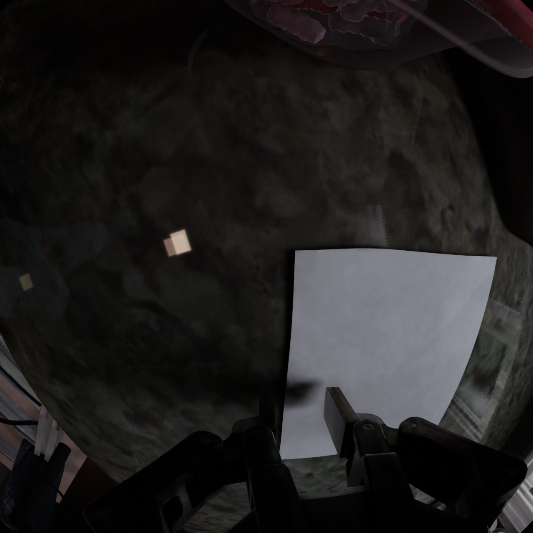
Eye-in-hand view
- What planar nudge makes the fingers point straight at the spot at pixel (324, 378)?
- right 0.014m; up 0.013m
- Which way and how far, horizontally and vertically, to line the fingers up with the spot at pixel (138, 466)?
- left 0.127m; down 0.093m
- Alignment to the spot at pixel (339, 373), two components please: lateral and vertical.
- right 0.023m; up 0.015m
